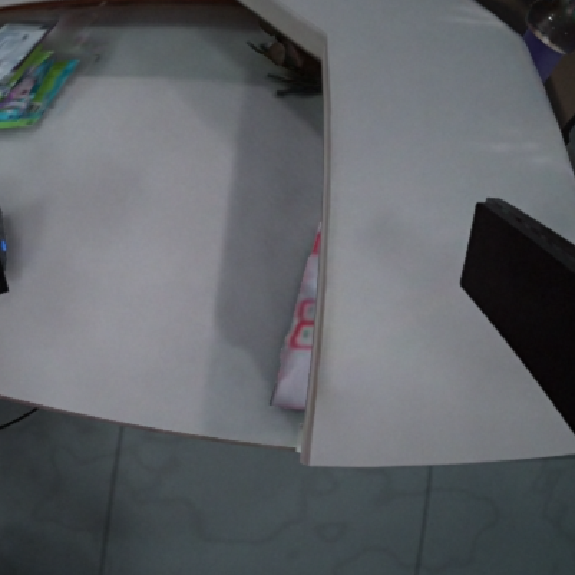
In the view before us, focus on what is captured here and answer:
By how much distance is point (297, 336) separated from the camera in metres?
0.397

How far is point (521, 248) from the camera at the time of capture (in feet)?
0.230

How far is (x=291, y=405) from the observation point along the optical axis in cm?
37.3

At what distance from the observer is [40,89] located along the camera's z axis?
467 millimetres

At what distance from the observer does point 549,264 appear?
62 millimetres

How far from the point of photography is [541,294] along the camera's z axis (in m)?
0.064

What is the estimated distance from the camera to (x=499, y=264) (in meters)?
0.077

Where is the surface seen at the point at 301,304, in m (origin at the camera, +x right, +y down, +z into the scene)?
(0.013, 0.015, 0.409)

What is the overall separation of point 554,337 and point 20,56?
0.557m

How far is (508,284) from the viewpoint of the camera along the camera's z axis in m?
0.074

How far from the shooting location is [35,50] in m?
0.435

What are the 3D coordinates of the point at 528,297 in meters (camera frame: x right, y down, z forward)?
(0.040, 0.002, 0.068)

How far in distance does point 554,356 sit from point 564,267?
1.3cm

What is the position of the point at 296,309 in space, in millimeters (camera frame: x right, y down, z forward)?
(8, 19, 407)
